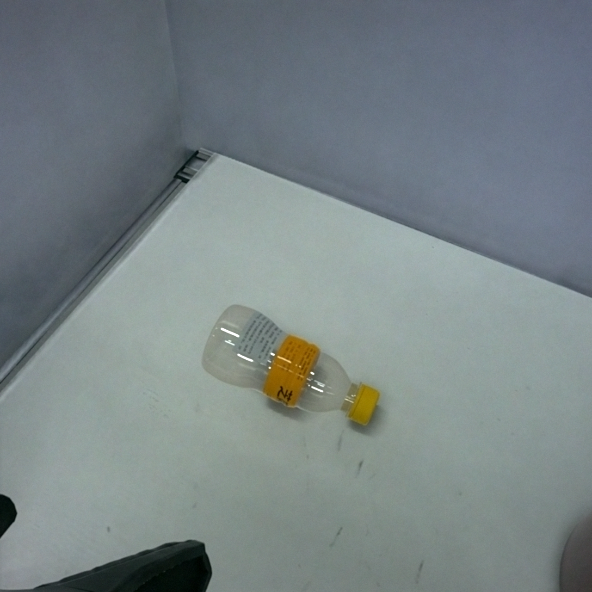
Question: Is the separation between pixel <134, 583> and the camera under 6.6 cm? Reply YES or NO.
Answer: NO

Question: Depth reading at the clear plastic bottle at <242, 334>?
Answer: 48.8 cm

Question: Seen from the camera, which is farther off, pixel <588, 591> or pixel <106, 574>?
Answer: pixel <588, 591>

Question: Estimate the camera's range to pixel <155, 571>.
Answer: 16.0 cm

Question: Which object, pixel <1, 373> or pixel <421, 231>, has more distance to the camera?
Answer: pixel <421, 231>

